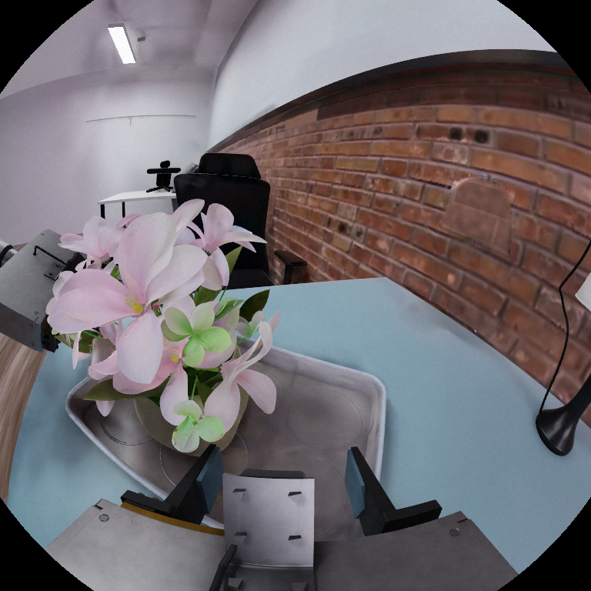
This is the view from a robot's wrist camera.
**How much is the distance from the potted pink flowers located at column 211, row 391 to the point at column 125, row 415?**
That's roughly 6.1 inches.

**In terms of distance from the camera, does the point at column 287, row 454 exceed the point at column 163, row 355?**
yes

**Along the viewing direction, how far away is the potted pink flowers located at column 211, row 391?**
5.6 inches, roughly.

